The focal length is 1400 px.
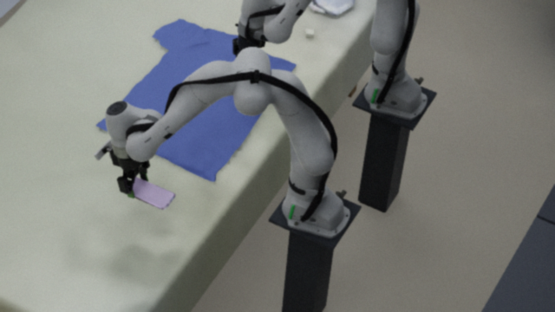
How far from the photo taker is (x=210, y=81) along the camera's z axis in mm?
4027

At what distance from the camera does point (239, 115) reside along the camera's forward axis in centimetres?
486.0

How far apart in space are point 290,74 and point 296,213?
57.5cm

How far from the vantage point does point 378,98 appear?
4.826 meters

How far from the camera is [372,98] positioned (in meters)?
4.898

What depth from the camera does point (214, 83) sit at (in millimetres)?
4025

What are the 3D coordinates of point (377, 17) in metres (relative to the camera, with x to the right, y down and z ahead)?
(0.332, -0.459, 4.627)

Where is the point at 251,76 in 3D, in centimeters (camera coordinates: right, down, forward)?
(-7.6, -22.9, 402.6)

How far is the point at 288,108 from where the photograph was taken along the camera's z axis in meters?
4.134

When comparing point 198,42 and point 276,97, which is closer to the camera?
point 276,97

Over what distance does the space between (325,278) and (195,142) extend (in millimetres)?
650

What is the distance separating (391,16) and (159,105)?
34.52 inches

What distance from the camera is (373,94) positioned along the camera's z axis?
4886mm

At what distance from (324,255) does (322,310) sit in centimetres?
36.9

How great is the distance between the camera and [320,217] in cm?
447.9

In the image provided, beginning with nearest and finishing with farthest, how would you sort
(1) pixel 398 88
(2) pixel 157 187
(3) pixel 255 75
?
(3) pixel 255 75
(2) pixel 157 187
(1) pixel 398 88
